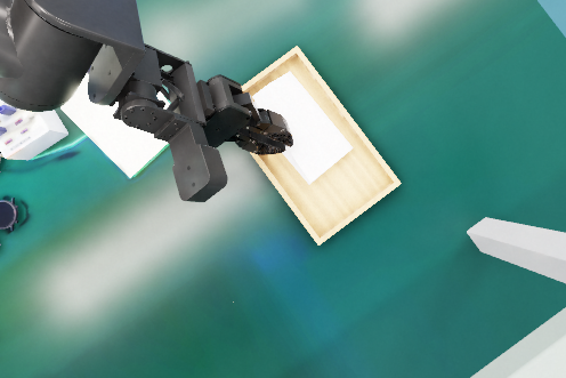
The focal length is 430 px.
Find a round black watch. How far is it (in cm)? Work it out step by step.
Pixel: (5, 212)
Endpoints: (3, 199), (3, 229)
Size in pixels = 229 − 199 = 30 px
Actual size ≈ 4.6 cm
Distance = focal length × actual size / size in pixels = 430 × 4.6 / 30 = 65.9 cm
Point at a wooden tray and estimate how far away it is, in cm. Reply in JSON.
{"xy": [245, 86], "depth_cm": 66.8}
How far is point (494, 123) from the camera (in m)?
0.686
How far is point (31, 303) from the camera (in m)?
0.676
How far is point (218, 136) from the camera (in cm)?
53.6
